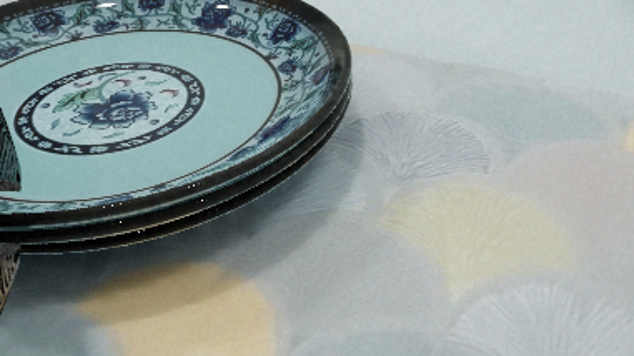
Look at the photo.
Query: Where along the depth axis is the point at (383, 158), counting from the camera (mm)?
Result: 268 mm
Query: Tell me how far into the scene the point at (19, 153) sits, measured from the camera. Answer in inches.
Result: 9.7 in
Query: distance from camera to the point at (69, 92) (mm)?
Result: 282 mm
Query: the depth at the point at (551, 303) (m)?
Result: 0.212 m
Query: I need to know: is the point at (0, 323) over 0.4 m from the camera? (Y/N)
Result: N
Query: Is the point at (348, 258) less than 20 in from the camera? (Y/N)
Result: Y
